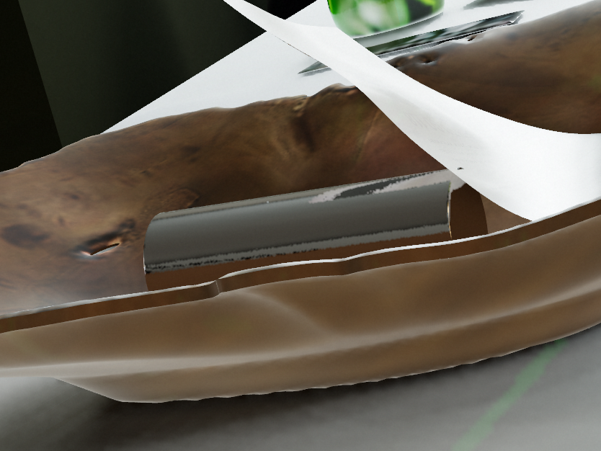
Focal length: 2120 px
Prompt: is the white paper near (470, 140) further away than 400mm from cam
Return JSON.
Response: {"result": true}

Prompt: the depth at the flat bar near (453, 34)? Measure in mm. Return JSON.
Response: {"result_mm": 1020}

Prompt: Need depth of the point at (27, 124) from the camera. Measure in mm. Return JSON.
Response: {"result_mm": 2062}

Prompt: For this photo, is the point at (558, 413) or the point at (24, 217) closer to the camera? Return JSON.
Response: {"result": "point at (558, 413)"}

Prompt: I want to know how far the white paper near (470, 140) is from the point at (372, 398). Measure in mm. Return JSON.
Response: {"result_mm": 98}

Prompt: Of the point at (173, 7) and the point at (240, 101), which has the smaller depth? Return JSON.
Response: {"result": "point at (240, 101)"}

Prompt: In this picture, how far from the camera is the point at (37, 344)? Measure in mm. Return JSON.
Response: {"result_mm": 429}

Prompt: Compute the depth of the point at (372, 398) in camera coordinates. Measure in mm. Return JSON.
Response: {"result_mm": 455}

